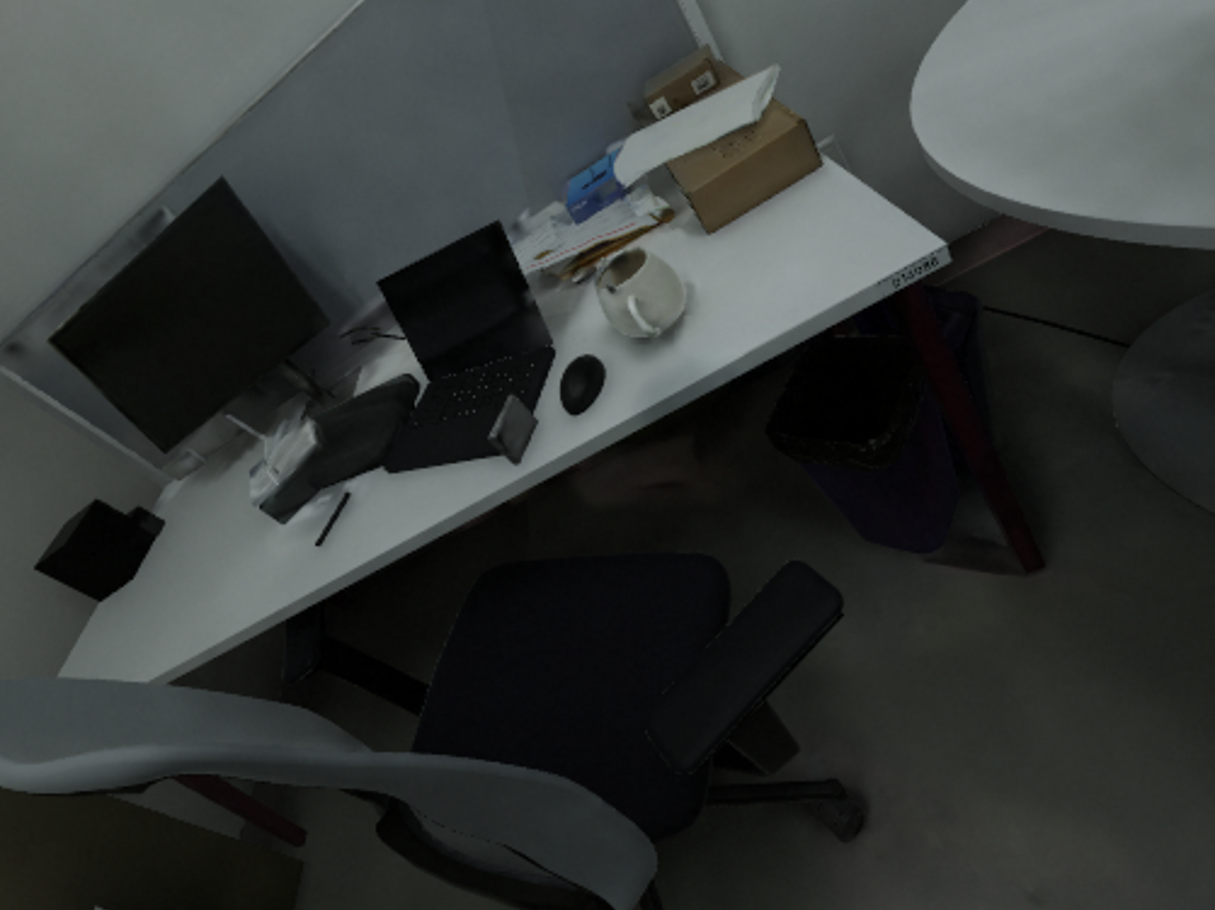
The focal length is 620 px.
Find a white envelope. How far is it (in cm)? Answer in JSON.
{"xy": [629, 161], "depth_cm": 110.6}
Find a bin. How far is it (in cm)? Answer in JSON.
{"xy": [864, 423], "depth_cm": 123.1}
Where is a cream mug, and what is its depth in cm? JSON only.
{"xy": [636, 287], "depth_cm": 81.9}
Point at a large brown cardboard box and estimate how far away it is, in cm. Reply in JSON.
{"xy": [733, 173], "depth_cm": 90.6}
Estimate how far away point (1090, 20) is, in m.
0.76
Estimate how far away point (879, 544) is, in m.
1.25
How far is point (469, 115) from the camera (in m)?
1.27
